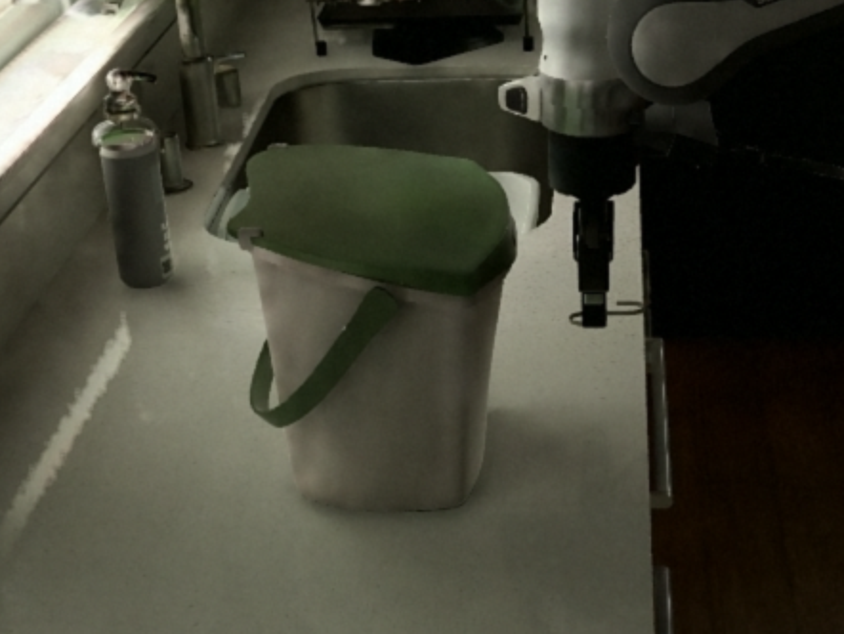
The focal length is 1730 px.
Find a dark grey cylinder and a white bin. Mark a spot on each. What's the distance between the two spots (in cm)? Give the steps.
Dark grey cylinder: pixel (136, 165), depth ≈ 173.3 cm
White bin: pixel (365, 295), depth ≈ 123.3 cm
Gap in the image plane ≈ 31.1 cm
Depth gap = 173.3 − 123.3 = 50.0 cm
Total distance = √(gap in the image plane² + depth gap²) = √(31.1² + 50.0²) = 58.9 cm
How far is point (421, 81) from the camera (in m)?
2.491
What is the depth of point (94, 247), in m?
1.911
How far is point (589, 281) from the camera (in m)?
1.472
